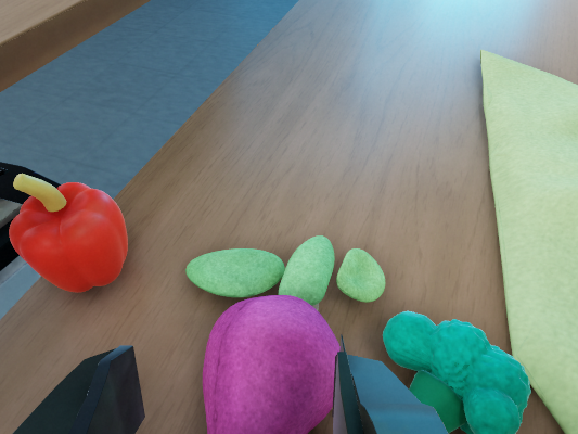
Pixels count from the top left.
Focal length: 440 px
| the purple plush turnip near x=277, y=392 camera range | 14.8 cm |
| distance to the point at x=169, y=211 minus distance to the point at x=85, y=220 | 7.9 cm |
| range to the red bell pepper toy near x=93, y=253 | 18.8 cm |
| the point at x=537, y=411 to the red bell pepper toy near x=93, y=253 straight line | 19.8 cm |
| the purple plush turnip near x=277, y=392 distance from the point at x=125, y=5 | 21.8 cm |
